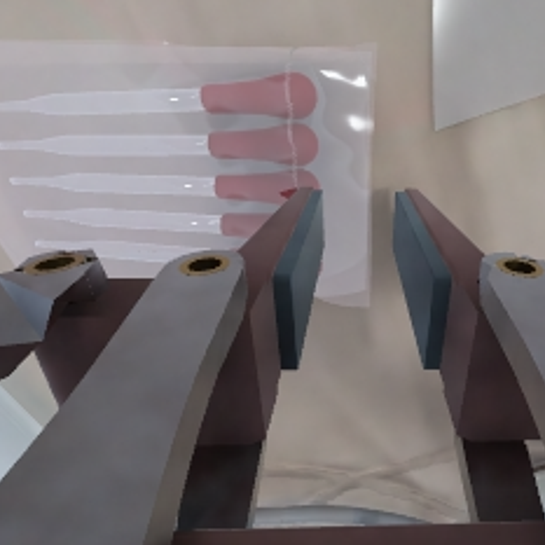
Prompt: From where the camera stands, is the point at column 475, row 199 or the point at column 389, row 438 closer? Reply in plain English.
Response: That's the point at column 475, row 199.

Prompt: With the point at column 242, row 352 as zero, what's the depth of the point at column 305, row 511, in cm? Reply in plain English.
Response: It's 14.2 cm farther away.

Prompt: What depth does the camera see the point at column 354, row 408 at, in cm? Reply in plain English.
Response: Depth: 19.2 cm.

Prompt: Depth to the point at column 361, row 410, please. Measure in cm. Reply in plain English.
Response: Its depth is about 19.1 cm.

